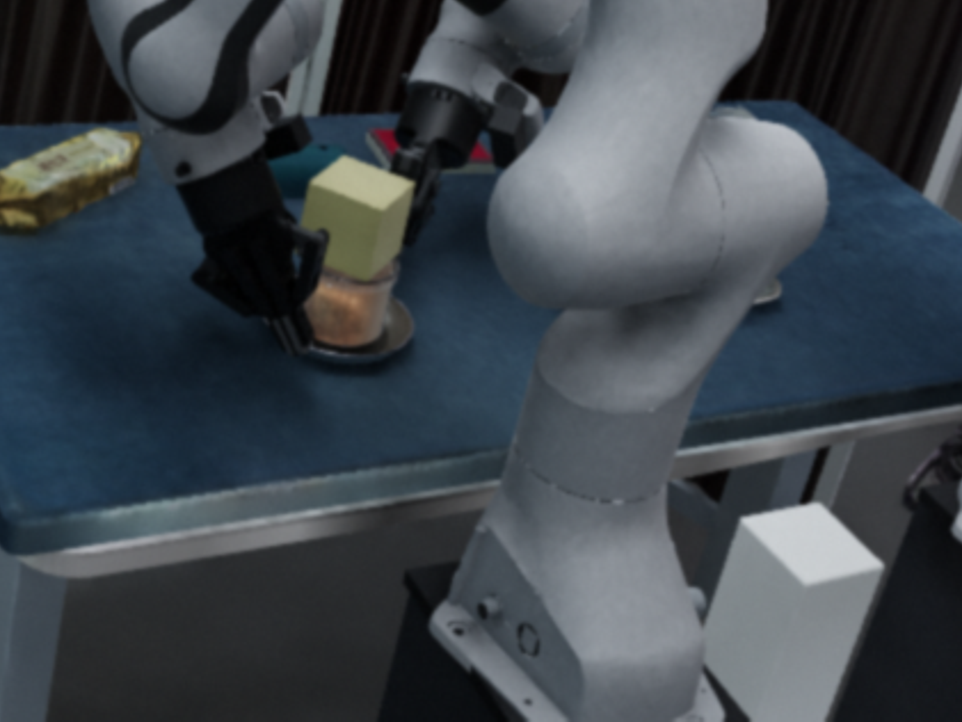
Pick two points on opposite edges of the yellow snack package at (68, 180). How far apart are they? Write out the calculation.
Actual size ≈ 6.5 cm
Edge pixels: (52, 146), (82, 209)
Size in the image = √((82 - 52)² + (209 - 146)²) = 70 px
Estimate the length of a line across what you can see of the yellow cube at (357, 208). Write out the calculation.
Actual size ≈ 9.7 cm
Edge pixels: (334, 269), (373, 166)
Size in the image = √((373 - 334)² + (269 - 166)²) = 110 px
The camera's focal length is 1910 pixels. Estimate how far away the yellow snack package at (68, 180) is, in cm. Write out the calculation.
Depth = focal length · actual size / size in the image = 1910 · 6.5 / 70 = 177.4 cm
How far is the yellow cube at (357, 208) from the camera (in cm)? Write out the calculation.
Depth = focal length · actual size / size in the image = 1910 · 9.7 / 110 = 168.4 cm
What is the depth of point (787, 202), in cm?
123.1
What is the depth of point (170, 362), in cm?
156.9
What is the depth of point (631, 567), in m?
1.279
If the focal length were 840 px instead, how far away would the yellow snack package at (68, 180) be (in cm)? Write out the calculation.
Depth = focal length · actual size / size in the image = 840 · 6.5 / 70 = 78.0 cm
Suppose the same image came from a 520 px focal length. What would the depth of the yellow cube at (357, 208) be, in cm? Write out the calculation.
Depth = focal length · actual size / size in the image = 520 · 9.7 / 110 = 45.9 cm
